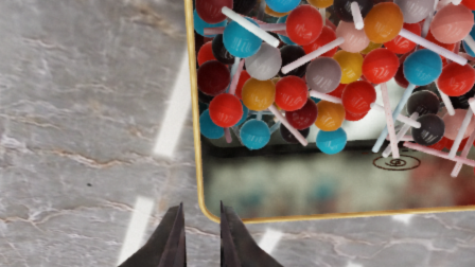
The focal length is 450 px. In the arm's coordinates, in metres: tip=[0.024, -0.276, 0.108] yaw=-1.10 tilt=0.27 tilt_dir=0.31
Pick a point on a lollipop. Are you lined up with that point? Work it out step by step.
Lollipop: at (387, 65)
Going straight down, the gripper lands at: (198, 156)
Gap right in the picture ~ 0.073 m
Gap up in the picture ~ 0.020 m
Picture right, in the arm's axes = (cos(yaw), sin(yaw)) = (cos(-1.10), sin(-1.10)) = (0.454, -0.891)
Picture up, in the arm's axes = (-sin(yaw), cos(yaw)) = (0.891, 0.454)
Move = gap right * picture right + gap up * picture up = 0.073 * (0.454, -0.891) + 0.020 * (0.891, 0.454) = (0.051, -0.056) m
Target = tip + move = (0.024, -0.276) + (0.051, -0.056) = (0.075, -0.332) m
Length of the move = sqrt(0.051**2 + (-0.056)**2) = 0.076 m
Lined up (within 0.02 m)? 0.076 >= 0.02, so no
